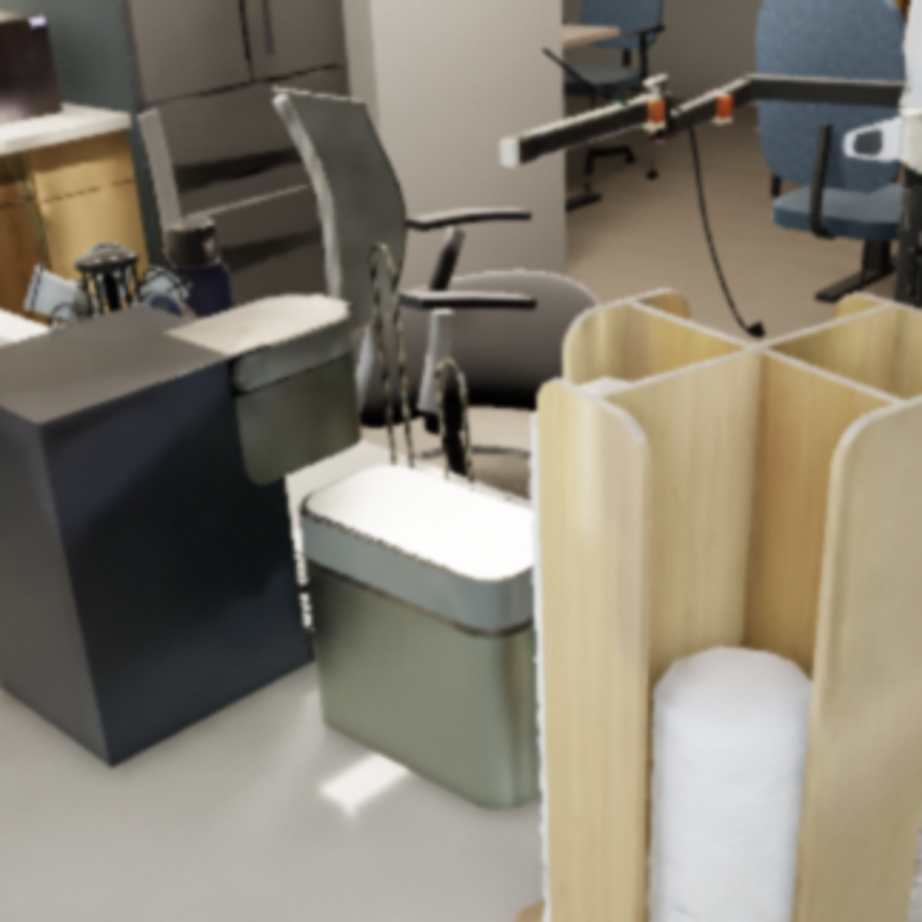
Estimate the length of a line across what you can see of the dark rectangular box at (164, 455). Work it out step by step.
Real size ≈ 38.1 cm
Opposite edges: (127, 308), (228, 707)
Size in the image = √((228 − 127)² + (707 − 308)²) = 412 px
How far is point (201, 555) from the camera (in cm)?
122.9
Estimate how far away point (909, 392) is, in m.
0.810
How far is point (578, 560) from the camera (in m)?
0.759
